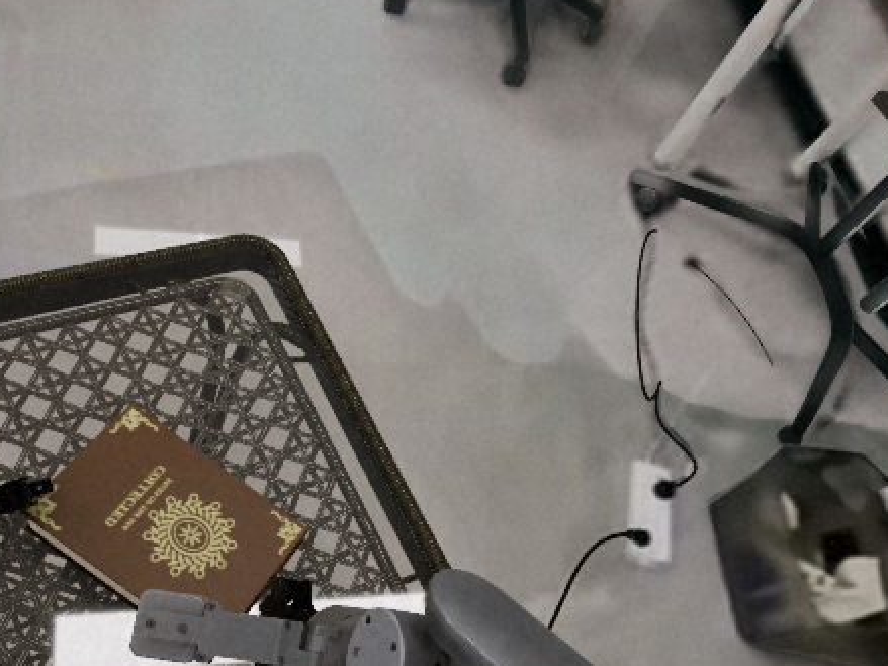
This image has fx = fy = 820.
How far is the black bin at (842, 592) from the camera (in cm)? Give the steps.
Real size ≈ 47.1 cm
Opposite edges: (789, 443), (848, 665)
Size in pixels = sqrt((848 - 789)^2 + (665 - 443)^2) = 230 px
Distance from the camera = focal length * real size / size in pixels = 820 * 47.1 / 230 = 167.9 cm
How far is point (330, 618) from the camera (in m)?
0.549
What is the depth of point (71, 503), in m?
0.750
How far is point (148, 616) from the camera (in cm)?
51.0
